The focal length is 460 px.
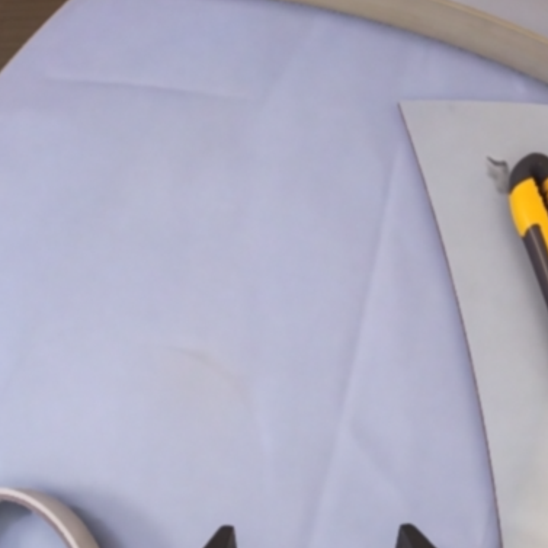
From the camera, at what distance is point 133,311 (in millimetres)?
198

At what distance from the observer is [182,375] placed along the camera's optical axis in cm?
18.5

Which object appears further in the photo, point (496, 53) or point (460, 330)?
point (496, 53)

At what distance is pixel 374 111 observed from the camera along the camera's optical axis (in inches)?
9.45

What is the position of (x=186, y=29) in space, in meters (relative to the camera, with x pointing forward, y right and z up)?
(0.278, -0.059, 0.164)

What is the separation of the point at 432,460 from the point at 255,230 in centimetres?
12.6

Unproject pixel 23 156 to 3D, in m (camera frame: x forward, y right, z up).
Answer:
(0.241, -0.147, 0.072)

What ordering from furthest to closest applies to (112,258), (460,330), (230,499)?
(112,258), (460,330), (230,499)

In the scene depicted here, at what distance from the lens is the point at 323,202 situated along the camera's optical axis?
0.709ft

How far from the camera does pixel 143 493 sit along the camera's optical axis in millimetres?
166

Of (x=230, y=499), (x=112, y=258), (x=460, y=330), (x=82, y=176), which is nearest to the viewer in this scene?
(x=230, y=499)

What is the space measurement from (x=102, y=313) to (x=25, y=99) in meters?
0.172

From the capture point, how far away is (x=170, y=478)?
16.8 centimetres

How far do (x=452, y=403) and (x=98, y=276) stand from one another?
167 mm

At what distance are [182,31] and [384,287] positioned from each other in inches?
8.52

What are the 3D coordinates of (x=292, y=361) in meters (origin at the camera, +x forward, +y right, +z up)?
(0.186, 0.008, -0.036)

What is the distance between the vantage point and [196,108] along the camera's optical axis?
0.245m

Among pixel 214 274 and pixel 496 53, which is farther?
pixel 496 53

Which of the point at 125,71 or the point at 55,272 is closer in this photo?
the point at 55,272

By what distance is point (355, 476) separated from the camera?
16.6cm

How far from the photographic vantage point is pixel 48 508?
0.487 ft

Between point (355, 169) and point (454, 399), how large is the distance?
0.119 metres

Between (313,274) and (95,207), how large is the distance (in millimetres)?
115
